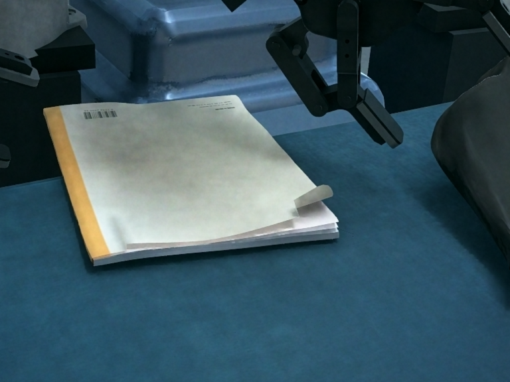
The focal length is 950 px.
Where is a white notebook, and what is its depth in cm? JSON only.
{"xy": [263, 197], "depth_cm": 58.1}
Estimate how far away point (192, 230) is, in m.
0.54
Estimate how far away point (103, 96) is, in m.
0.87
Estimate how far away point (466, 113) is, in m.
0.59
